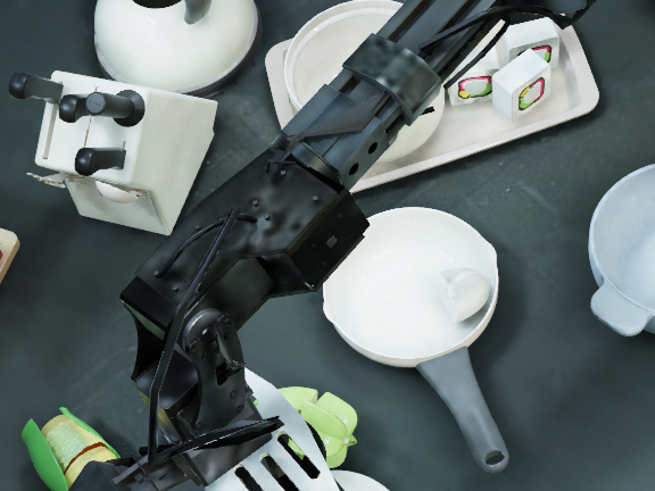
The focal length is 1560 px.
(1) camera distance: the point at (229, 282) less than the knife at (71, 103)?
Solution: Yes.
(2) What distance is there between the black cylinder at (124, 114) and the point at (622, 134) (millimetres)? Digits only.
Solution: 362
(3) Is the point at (412, 65) or the black cylinder at (124, 114) the nearer one?
Solution: point at (412, 65)
